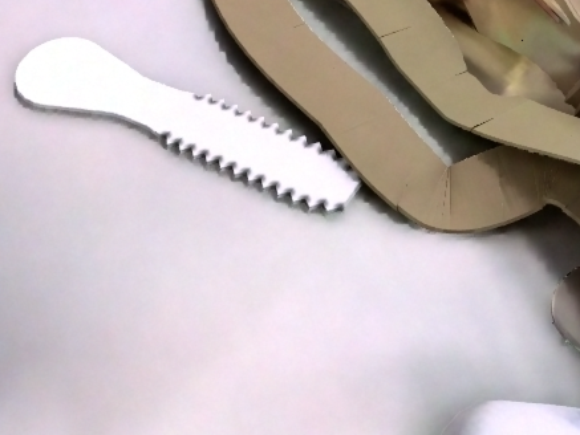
Operator: Looking at this photo, what's the depth of the spot at pixel (x=548, y=5)? Measure in cm.
Robot: 48.7
Operator: From this vantage point, how far off is the flat serrated strip seen at (x=61, y=81)? Measure in cm.
Robot: 48.8
Operator: Tell me how far into the scene the spot at pixel (x=578, y=24) sits, measured from the camera. Measure in cm.
Robot: 48.0
Operator: Estimate depth: the spot at pixel (x=466, y=72). Measure in cm.
Robot: 49.6
Operator: The spot at pixel (x=278, y=133) — depth? Measure in cm.
Robot: 47.4
Operator: how far away is the spot at pixel (x=572, y=74) from the camera in this shot
Measure in cm.
Robot: 47.6
Operator: need distance the flat serrated strip seen at (x=61, y=81) to the spot at pixel (x=572, y=74)
Measure in cm.
Robot: 23.7
Operator: How far apart, point to point, are the spot at pixel (x=258, y=24) and the spot at pixel (x=173, y=88)? Measure in cm.
Robot: 5.7
